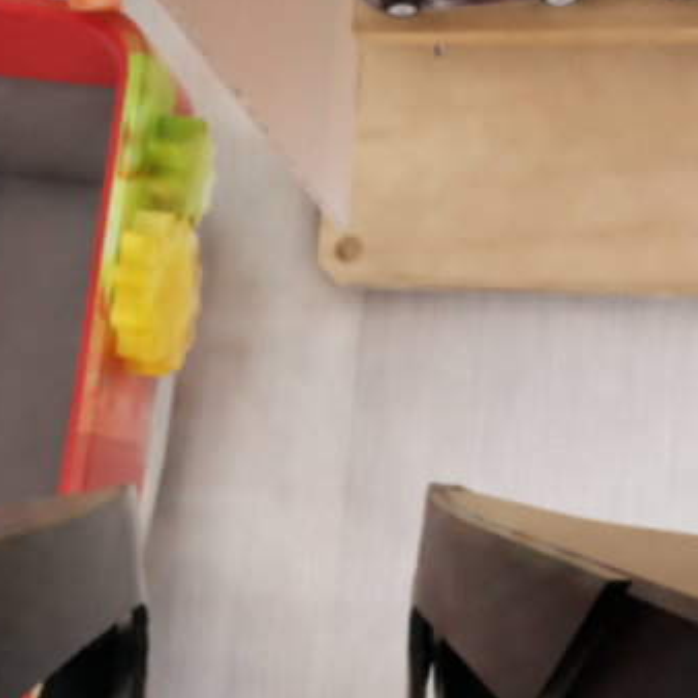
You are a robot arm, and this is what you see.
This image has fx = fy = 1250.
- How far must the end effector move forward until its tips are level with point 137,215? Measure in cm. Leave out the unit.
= 17.9
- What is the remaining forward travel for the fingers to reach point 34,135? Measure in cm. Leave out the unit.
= 26.6
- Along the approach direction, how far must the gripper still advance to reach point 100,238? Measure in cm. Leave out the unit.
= 17.5
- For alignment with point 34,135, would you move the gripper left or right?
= left
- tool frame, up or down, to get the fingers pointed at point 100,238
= down
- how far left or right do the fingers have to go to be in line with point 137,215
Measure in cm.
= 3.4 left
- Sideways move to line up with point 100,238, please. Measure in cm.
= 4.2 left
